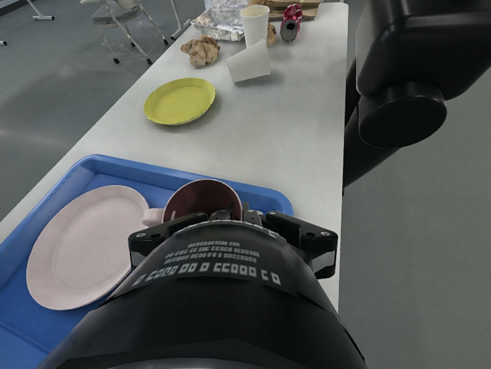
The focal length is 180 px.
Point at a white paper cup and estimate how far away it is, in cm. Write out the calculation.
Pixel: (258, 22)
Opposite edges: (243, 28), (267, 23)
Size in the image = sqrt((267 - 243)**2 + (28 - 23)**2) = 25 px
True size ~ 6.6 cm
Distance = focal length * true size / size in the image = 180 * 6.6 / 25 = 47.5 cm
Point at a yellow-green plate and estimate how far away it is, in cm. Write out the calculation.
Pixel: (195, 97)
Opposite edges: (143, 110), (215, 92)
Size in the image = sqrt((215 - 143)**2 + (110 - 92)**2) = 74 px
True size ~ 18.2 cm
Distance = focal length * true size / size in the image = 180 * 18.2 / 74 = 44.3 cm
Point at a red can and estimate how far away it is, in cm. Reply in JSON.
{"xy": [289, 28], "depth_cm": 54.1}
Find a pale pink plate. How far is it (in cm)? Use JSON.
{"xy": [83, 248], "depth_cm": 28.3}
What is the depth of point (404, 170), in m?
1.127
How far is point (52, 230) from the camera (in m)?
0.293
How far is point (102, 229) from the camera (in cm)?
29.6
